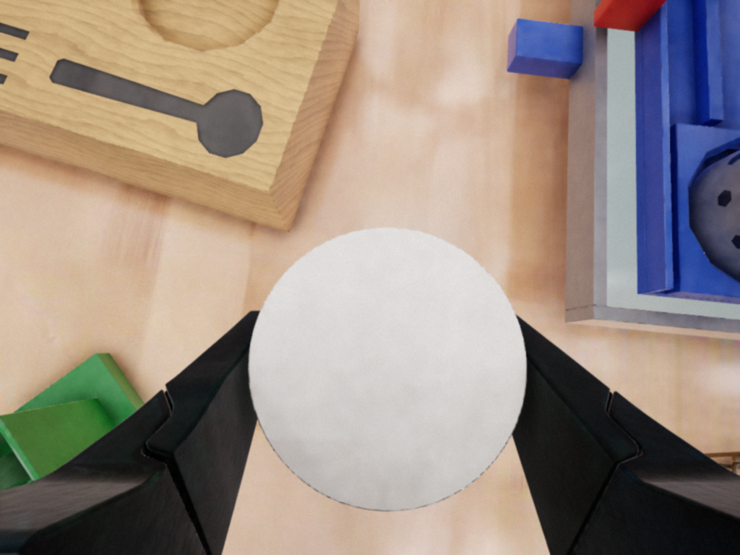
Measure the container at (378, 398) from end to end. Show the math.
True size ≈ 5.8 cm
Endpoints: (387, 227), (387, 511)
Apparent size = 511 − 227 = 284 px
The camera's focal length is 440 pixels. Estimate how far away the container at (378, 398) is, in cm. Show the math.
Distance = focal length × true size ÷ apparent size = 440 × 5.8 ÷ 284 = 9.0 cm
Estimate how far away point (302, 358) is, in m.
0.09
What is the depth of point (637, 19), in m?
0.20
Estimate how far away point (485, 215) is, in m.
0.25
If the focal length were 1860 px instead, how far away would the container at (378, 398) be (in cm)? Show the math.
Distance = focal length × true size ÷ apparent size = 1860 × 5.8 ÷ 284 = 38.0 cm
